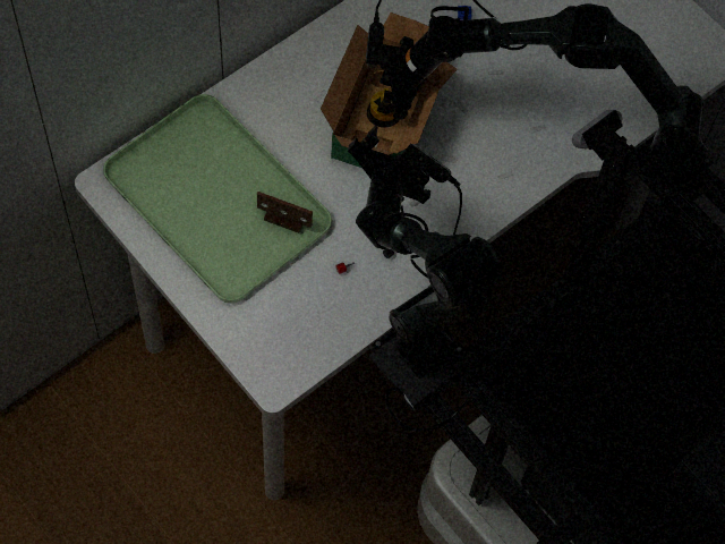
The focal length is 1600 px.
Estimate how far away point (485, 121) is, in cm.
304.4
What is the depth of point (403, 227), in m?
2.499
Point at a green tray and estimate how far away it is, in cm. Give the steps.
Position in the image: (201, 170)
Opposite edges: (167, 243), (266, 149)
Size in the image = √((266 − 167)² + (243 − 149)²) = 137 px
True size ≈ 26.2 cm
Distance from the camera = focal length × true size / size in the image = 1600 × 26.2 / 137 = 306.0 cm
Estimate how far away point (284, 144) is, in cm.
300.3
